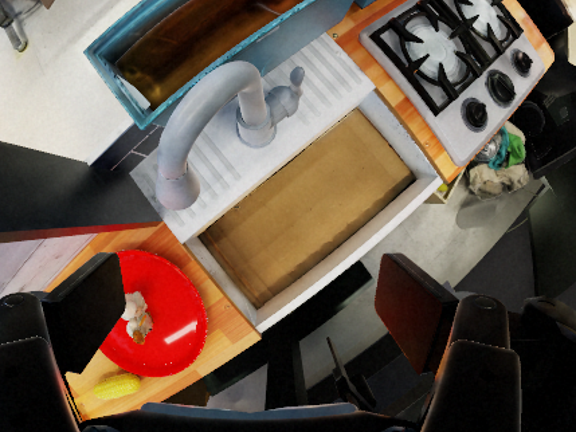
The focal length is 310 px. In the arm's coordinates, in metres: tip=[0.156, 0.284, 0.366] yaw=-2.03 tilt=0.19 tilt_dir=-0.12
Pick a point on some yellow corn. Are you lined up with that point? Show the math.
Yellow corn: at (124, 383)
Going straight down, the gripper lands at: (266, 214)
Gap right in the image ≈ -0.194 m
Gap up in the image ≈ -0.235 m
Image right, in the arm's axes = (cos(yaw), sin(yaw)) = (cos(-2.03), sin(-2.03)) = (-0.443, -0.896)
Image up, in the arm's axes = (-sin(yaw), cos(yaw)) = (0.896, -0.443)
Move = gap right × image right + gap up × image up = -0.194 × (-0.443, -0.896) + (-0.235) × (0.896, -0.443) = (-0.125, 0.278) m
New position = tip + move = (0.156, 0.284) + (-0.125, 0.278) = (0.031, 0.562) m
Distance to move = √((-0.125)² + 0.278²) = 0.305 m
Lined up (within 0.02 m)? 0.305 ≥ 0.02, so no
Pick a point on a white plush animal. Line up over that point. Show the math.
White plush animal: at (142, 322)
Going straight down, the gripper lands at: (266, 214)
Gap right in the image ≈ -0.146 m
Gap up in the image ≈ -0.127 m
Image right, in the arm's axes = (cos(yaw), sin(yaw)) = (cos(-2.03), sin(-2.03)) = (-0.443, -0.896)
Image up, in the arm's axes = (-sin(yaw), cos(yaw)) = (0.896, -0.443)
Move = gap right × image right + gap up × image up = -0.146 × (-0.443, -0.896) + (-0.127) × (0.896, -0.443) = (-0.049, 0.187) m
New position = tip + move = (0.156, 0.284) + (-0.049, 0.187) = (0.107, 0.471) m
Distance to move = √((-0.049)² + 0.187²) = 0.193 m
Lined up to begin with (within 0.02 m)? 0.193 ≥ 0.02, so no
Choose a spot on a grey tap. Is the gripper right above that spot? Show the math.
Grey tap: at (241, 79)
Going straight down, the gripper lands at: (266, 214)
Gap right in the image ≈ -0.011 m
Gap up in the image ≈ 0.094 m
Image right, in the arm's axes = (cos(yaw), sin(yaw)) = (cos(-2.03), sin(-2.03)) = (-0.443, -0.896)
Image up, in the arm's axes = (-sin(yaw), cos(yaw)) = (0.896, -0.443)
Move = gap right × image right + gap up × image up = -0.011 × (-0.443, -0.896) + 0.094 × (0.896, -0.443) = (0.089, -0.032) m
New position = tip + move = (0.156, 0.284) + (0.089, -0.032) = (0.245, 0.252) m
Distance to move = √(0.089² + (-0.032)²) = 0.095 m
Lined up (within 0.02 m)? 0.095 ≥ 0.02, so no
